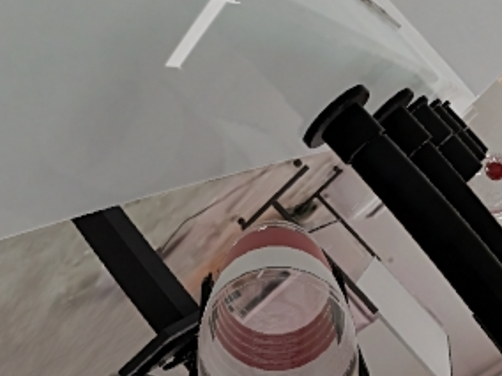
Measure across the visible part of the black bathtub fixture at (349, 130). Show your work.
Physical size: about 2.7 cm
Opposite edges: (327, 107), (364, 146)
Size in the image = sqrt((364 - 327)^2 + (146 - 107)^2) = 54 px
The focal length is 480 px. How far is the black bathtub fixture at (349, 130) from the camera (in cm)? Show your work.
Distance from the camera = focal length * physical size / size in the image = 480 * 2.7 / 54 = 24.0 cm
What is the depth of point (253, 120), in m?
0.18
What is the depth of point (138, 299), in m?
0.63
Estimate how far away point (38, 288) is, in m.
1.70
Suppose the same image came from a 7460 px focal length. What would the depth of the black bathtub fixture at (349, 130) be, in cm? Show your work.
Distance from the camera = focal length * physical size / size in the image = 7460 * 2.7 / 54 = 373.0 cm
